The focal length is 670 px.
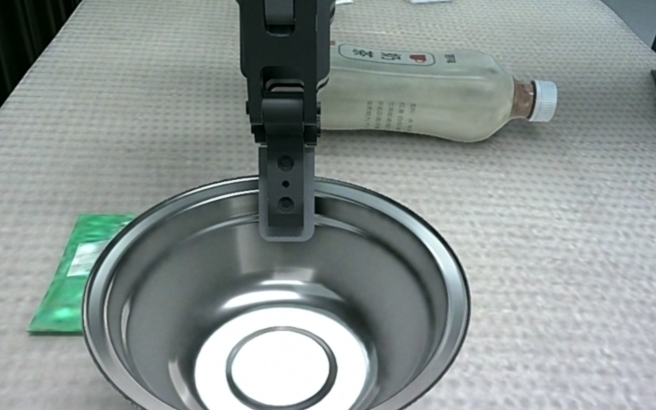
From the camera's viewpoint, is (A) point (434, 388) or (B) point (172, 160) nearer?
(A) point (434, 388)

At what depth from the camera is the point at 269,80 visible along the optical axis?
0.258m

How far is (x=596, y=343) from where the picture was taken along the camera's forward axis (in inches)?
13.67

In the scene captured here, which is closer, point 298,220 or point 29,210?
point 298,220

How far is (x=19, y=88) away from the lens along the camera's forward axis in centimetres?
54.0

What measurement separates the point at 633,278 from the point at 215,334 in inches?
10.21

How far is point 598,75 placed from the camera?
0.652 metres

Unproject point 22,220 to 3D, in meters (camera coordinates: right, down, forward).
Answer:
(-0.181, 0.010, 0.399)

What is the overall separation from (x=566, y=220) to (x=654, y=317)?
93 millimetres

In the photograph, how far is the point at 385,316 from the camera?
0.265 m

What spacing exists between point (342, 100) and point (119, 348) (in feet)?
1.036

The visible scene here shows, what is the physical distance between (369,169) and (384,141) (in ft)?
0.144

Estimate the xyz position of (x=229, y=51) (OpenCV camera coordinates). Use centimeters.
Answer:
(-9.1, -14.3, 63.4)

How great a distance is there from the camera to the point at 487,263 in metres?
0.396

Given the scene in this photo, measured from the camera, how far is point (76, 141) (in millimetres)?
478

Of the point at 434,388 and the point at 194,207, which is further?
the point at 434,388

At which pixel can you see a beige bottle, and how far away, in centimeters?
[422, 100], 49.5 centimeters

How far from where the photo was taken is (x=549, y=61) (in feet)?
2.203
